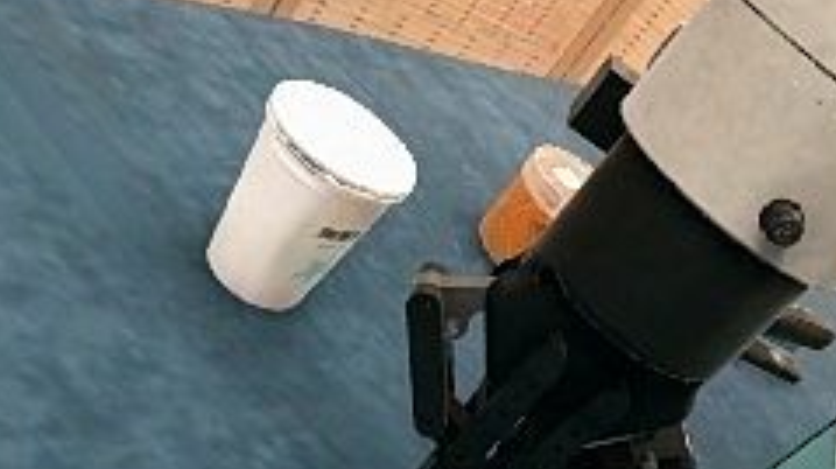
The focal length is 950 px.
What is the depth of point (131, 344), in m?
0.383
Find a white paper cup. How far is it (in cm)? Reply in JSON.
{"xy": [295, 201], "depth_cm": 40.6}
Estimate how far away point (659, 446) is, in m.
0.342
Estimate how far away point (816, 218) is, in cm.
25.2
